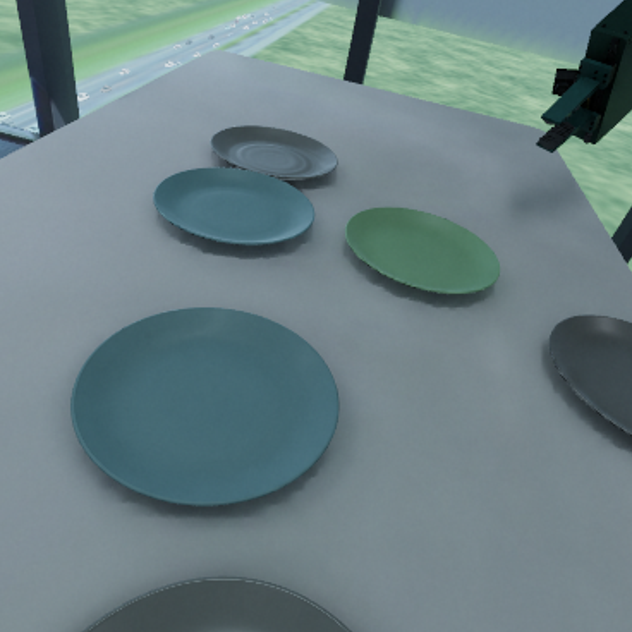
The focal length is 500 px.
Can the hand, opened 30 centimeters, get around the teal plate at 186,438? yes
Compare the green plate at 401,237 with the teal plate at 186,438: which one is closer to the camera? the teal plate
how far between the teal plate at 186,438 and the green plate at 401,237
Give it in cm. about 38.2 centimeters
